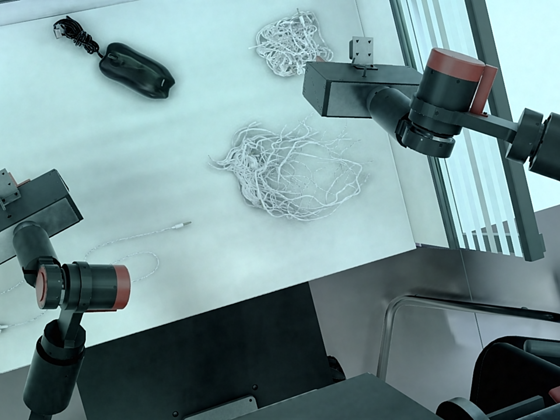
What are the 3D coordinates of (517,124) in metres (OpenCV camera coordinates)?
(0.233, -0.084, 0.717)

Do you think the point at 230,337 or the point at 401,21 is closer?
the point at 401,21

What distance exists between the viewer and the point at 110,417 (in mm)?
1585

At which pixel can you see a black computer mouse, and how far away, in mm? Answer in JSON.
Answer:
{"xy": [155, 75], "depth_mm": 1126}

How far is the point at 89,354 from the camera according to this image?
5.151 feet

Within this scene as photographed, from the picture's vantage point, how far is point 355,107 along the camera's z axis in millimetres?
849

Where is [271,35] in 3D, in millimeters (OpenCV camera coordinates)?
(-13, -284, 1192)

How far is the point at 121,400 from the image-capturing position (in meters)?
1.590

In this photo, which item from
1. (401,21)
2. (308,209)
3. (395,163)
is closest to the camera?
(401,21)

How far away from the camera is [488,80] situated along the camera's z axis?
0.697m

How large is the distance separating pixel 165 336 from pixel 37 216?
2.391ft

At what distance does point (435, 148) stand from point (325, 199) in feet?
1.646

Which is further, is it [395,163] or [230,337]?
[230,337]

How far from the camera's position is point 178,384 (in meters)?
1.621

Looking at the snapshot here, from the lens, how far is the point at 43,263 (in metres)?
0.847

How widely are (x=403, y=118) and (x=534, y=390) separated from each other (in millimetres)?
727

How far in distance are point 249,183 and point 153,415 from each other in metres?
0.690

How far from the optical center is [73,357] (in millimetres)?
899
